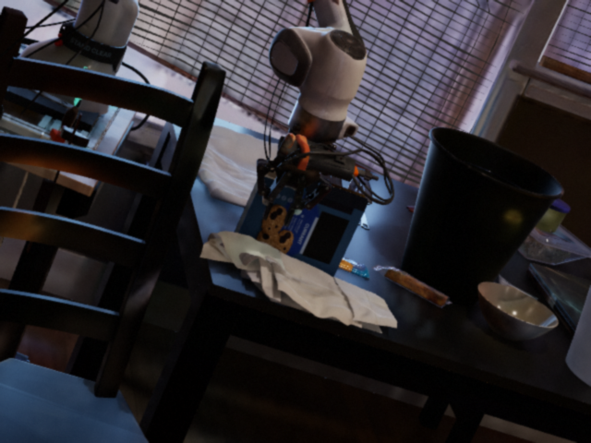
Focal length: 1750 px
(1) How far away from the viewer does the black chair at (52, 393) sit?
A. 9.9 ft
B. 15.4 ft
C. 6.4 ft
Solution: A
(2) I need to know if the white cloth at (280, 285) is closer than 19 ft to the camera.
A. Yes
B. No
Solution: A
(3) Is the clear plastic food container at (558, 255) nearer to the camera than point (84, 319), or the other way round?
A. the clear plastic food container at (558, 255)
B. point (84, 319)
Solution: B
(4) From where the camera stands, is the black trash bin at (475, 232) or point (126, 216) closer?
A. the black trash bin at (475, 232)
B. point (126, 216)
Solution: A
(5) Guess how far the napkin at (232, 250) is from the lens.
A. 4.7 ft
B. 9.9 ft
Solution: B
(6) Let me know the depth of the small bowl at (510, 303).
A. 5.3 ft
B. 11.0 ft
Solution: B
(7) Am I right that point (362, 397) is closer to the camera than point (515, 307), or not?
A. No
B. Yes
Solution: A
